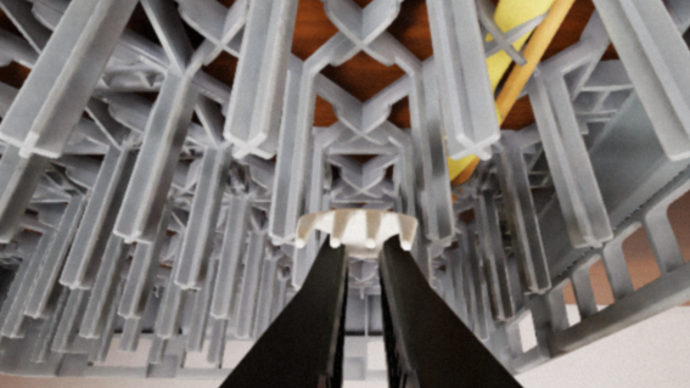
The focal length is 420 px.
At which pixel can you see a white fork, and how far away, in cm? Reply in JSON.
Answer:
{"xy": [360, 236], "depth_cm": 11.4}

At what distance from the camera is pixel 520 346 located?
360 mm

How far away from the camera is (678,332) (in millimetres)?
511

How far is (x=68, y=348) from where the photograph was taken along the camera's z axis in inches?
13.33

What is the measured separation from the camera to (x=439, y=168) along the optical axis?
153 millimetres

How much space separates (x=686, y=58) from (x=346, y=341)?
384 mm

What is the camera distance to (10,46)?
0.177 meters

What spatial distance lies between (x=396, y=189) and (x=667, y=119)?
16.5 centimetres

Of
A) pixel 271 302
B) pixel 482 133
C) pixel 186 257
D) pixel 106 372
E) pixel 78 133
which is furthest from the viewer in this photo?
pixel 106 372

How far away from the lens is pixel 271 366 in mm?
76

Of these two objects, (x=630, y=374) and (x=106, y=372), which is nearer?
(x=106, y=372)

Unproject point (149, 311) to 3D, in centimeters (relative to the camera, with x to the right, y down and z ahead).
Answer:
(-21.2, 12.8, 46.0)

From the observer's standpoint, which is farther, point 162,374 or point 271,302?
point 162,374

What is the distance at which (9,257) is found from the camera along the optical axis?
0.371m

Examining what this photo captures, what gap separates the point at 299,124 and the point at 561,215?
0.589 feet

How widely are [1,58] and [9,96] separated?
3.8cm

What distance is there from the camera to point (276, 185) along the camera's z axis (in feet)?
0.493

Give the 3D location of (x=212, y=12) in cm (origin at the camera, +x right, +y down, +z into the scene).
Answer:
(-5.0, -6.9, 15.9)
